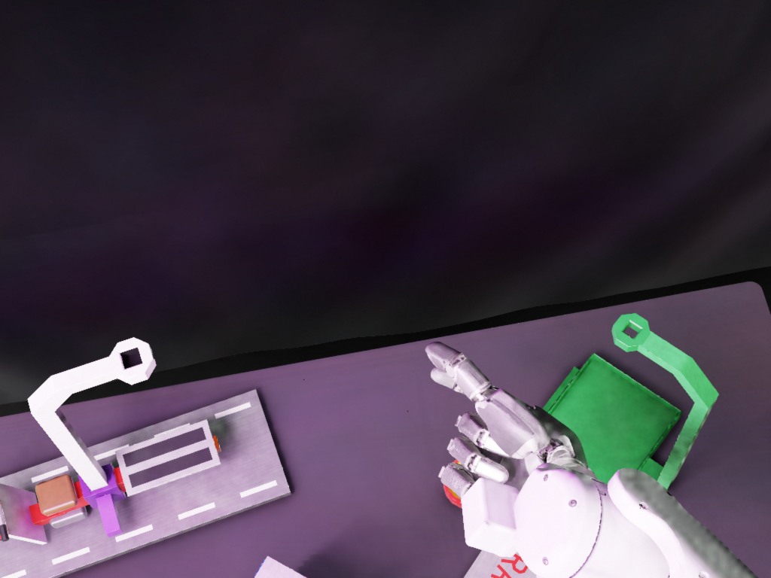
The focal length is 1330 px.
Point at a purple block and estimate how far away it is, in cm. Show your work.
Location: (112, 524)
Edges: (103, 495), (115, 534)
Size in the image = sqrt((115 - 103)^2 + (534 - 495)^2) = 41 px
Actual size ≈ 3.8 cm
Distance from the camera = focal length * actual size / size in the image = 1330 * 3.8 / 41 = 123.3 cm
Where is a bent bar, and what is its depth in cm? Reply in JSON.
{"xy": [132, 363], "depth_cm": 104.2}
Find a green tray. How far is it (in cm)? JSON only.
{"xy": [609, 421], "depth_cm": 129.5}
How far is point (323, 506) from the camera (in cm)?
127.6
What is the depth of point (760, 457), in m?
1.277
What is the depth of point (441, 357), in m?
1.061
